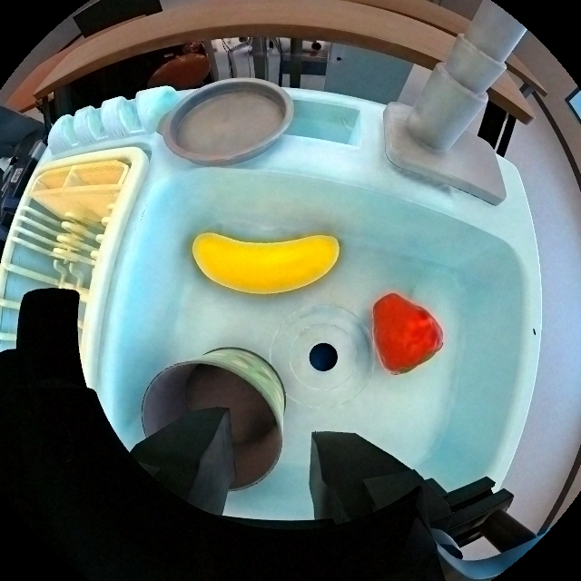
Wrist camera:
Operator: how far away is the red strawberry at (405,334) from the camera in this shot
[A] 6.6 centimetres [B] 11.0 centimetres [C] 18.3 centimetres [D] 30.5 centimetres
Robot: B
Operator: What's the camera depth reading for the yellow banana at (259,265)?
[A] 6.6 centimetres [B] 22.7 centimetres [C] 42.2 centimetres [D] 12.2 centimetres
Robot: D
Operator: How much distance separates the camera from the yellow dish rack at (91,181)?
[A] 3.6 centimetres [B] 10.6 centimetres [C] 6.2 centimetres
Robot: B
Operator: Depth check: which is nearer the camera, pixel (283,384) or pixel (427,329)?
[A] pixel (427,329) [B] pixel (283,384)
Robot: A
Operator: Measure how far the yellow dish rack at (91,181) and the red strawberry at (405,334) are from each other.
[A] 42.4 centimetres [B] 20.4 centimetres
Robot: B
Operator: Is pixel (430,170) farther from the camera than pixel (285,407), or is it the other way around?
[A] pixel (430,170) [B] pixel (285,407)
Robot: B
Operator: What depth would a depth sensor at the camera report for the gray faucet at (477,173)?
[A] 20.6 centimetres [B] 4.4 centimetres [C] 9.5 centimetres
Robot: C
